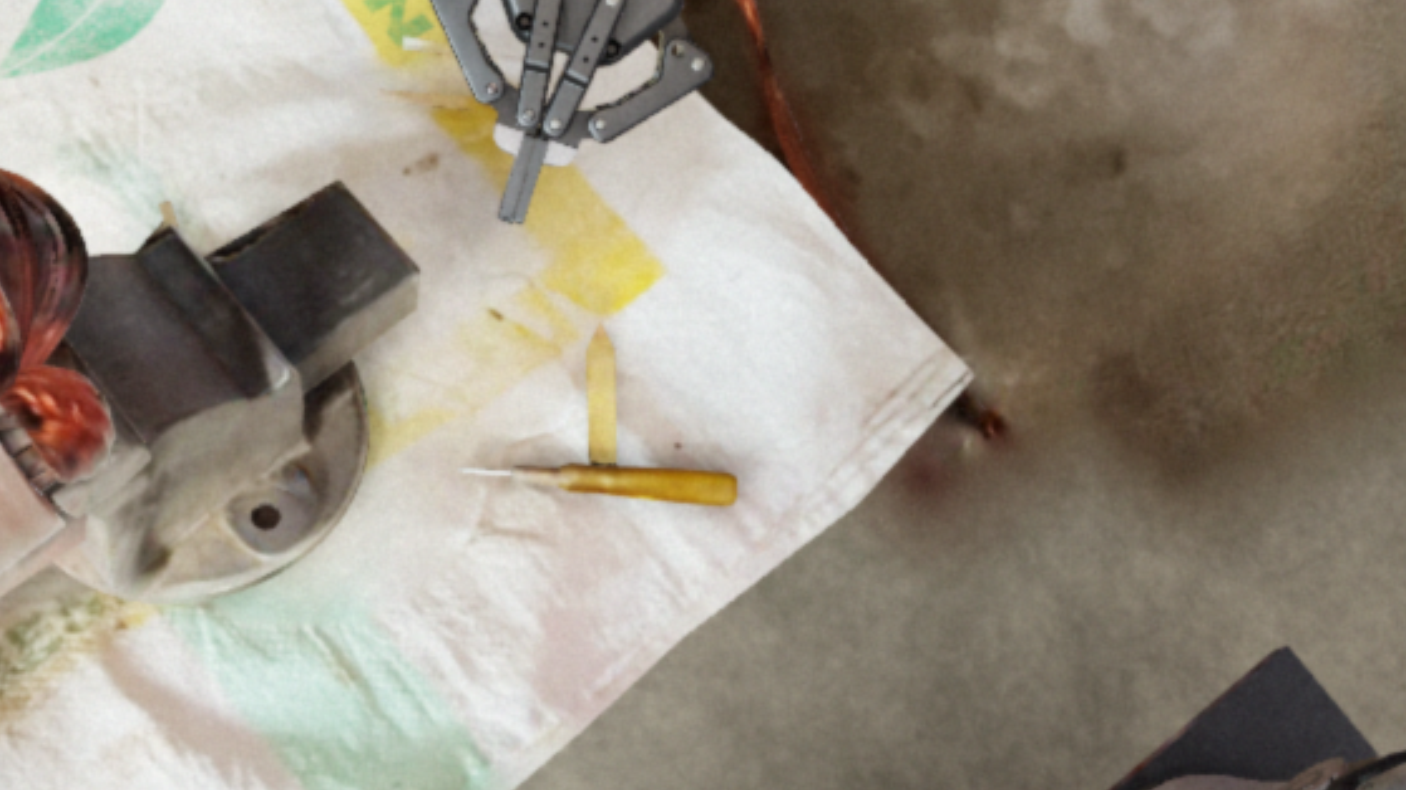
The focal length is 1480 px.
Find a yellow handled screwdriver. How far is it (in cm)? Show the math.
Location: (619, 484)
Edges: (457, 468), (736, 490)
Size in the image = sqrt((736 - 457)^2 + (490 - 468)^2) = 280 px
Real size ≈ 13.2 cm
Depth = focal length * real size / size in the image = 1480 * 13.2 / 280 = 69.8 cm
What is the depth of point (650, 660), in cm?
67.0
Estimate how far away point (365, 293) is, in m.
0.644
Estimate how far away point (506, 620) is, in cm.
66.8
